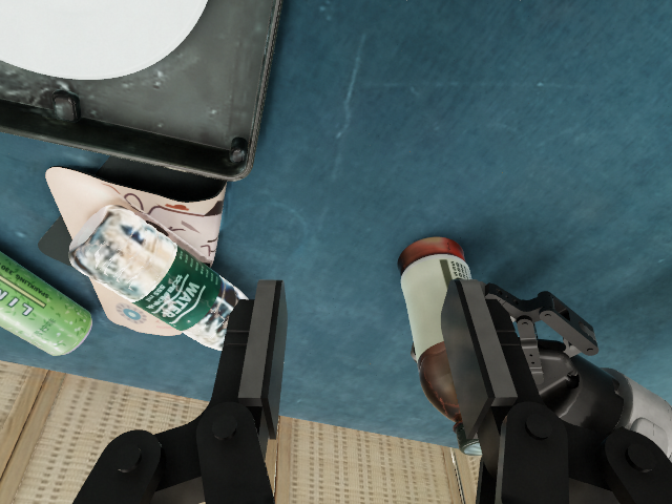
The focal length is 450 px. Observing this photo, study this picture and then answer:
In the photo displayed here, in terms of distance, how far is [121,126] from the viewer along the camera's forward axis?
33.7cm

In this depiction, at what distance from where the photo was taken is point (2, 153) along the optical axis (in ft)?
1.16

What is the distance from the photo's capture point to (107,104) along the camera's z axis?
1.066 ft

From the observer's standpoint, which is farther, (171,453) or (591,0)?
(591,0)

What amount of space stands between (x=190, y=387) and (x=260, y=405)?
58.1 centimetres

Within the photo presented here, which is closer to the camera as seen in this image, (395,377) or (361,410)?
(395,377)

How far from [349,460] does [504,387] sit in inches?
42.20

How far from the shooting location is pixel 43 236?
0.41m

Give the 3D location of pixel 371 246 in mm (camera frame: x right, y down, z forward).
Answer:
(35, -6, 444)

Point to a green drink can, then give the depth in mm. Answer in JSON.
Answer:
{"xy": [9, 295], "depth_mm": 407}

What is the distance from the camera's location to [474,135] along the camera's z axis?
36.1 cm

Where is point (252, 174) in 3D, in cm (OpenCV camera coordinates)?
(-7.0, -6.5, 37.8)

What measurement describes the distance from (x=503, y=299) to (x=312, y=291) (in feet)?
0.67

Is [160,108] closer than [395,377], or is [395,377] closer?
[160,108]

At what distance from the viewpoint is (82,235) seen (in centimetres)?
37.5

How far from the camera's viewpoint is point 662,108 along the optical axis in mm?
352

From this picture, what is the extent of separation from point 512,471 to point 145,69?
1.063 ft

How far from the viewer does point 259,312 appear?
0.12 metres

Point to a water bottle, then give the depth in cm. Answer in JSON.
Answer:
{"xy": [118, 259], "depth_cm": 35.5}
